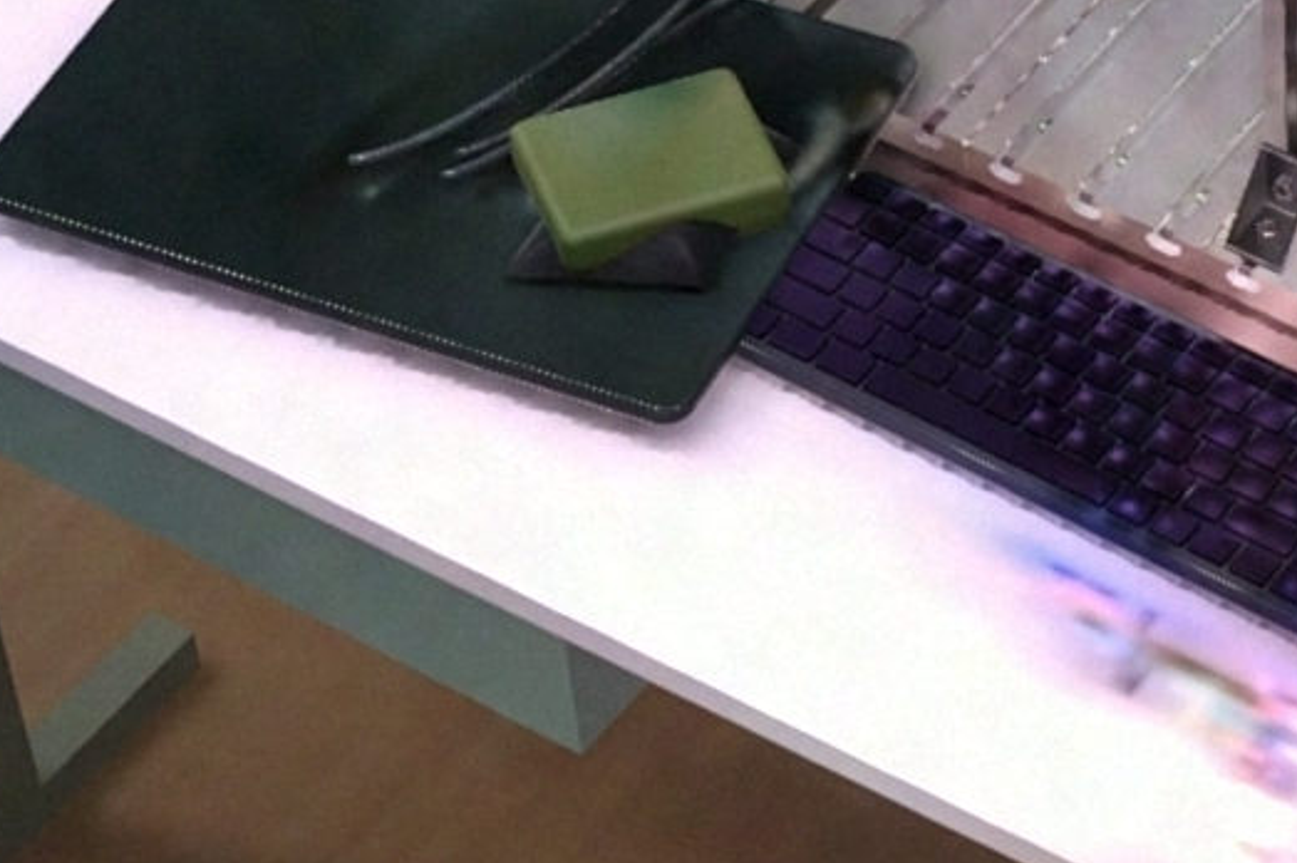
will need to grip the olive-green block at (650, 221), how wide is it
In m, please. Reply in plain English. That'd be about 0.11 m.
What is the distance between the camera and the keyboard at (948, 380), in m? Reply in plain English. Looks like 2.33 m.
